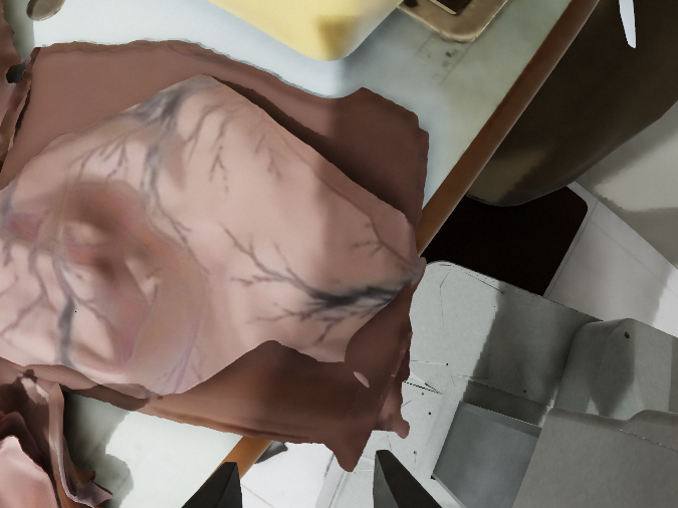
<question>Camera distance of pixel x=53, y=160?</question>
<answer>approximately 204mm</answer>
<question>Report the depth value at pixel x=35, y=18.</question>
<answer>approximately 228mm</answer>
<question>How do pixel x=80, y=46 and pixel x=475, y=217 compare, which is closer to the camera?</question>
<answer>pixel x=80, y=46</answer>
